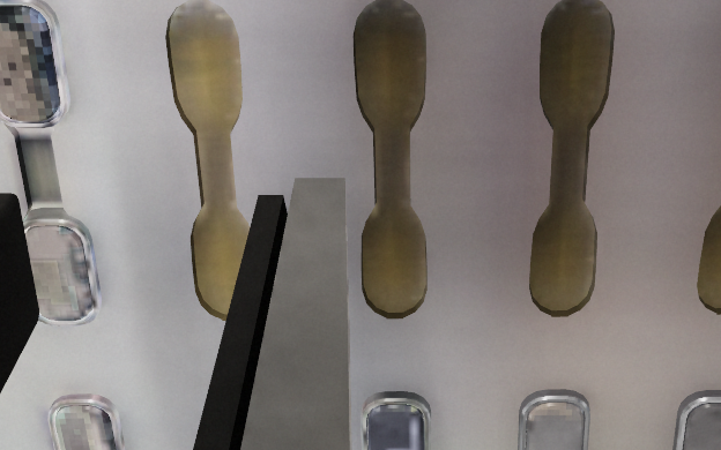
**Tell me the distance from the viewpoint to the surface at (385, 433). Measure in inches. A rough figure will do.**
It's 6 inches away.

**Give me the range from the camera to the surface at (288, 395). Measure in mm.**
Somewhere near 65 millimeters.

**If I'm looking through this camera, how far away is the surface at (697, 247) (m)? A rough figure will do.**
It's roughly 0.13 meters from the lens.

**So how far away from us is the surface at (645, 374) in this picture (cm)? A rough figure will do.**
Estimated at 14 centimeters.

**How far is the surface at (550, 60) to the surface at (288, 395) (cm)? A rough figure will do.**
Around 7 centimeters.

